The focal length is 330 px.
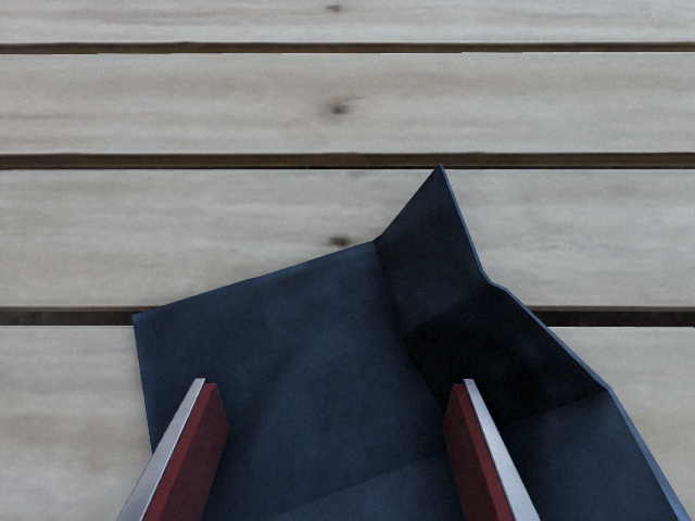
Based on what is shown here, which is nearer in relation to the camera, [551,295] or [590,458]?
[590,458]

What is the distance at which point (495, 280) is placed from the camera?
0.130m

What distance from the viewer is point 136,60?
0.556 feet

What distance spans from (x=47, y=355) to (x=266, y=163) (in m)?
0.114

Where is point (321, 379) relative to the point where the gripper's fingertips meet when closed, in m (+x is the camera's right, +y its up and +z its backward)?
(-0.005, 0.005, -0.011)

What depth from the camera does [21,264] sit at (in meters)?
0.134

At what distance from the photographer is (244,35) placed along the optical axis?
175 millimetres

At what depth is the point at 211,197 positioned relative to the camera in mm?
144

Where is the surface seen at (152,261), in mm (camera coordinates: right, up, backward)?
(-79, 0, -134)

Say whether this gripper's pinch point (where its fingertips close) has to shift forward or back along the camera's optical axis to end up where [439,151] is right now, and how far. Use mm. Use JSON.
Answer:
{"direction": "forward", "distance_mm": 45}

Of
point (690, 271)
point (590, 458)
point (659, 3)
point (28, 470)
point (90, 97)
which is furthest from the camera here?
point (659, 3)

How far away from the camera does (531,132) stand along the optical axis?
152mm

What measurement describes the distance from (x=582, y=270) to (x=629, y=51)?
0.139m

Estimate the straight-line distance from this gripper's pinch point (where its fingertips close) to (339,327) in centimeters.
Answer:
2.8

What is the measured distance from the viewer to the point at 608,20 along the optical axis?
0.178 m

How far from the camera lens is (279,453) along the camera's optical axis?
108 mm

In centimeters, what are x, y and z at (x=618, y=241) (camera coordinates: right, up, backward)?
(11.1, 0.8, -13.5)

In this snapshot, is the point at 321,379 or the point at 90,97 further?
the point at 90,97

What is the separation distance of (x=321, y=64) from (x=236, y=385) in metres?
0.155

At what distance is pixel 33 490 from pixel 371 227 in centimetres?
14.6

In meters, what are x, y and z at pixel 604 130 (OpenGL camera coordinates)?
(0.119, 0.060, -0.153)

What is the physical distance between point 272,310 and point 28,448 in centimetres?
9.2

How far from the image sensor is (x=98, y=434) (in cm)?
11.2

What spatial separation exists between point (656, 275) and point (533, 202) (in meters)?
0.053

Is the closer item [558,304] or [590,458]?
[590,458]

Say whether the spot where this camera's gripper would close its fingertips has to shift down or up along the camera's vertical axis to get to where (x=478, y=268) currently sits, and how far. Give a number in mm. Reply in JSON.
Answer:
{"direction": "up", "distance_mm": 44}

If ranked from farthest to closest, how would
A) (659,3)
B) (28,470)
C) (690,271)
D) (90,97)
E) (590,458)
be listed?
(659,3), (90,97), (690,271), (28,470), (590,458)
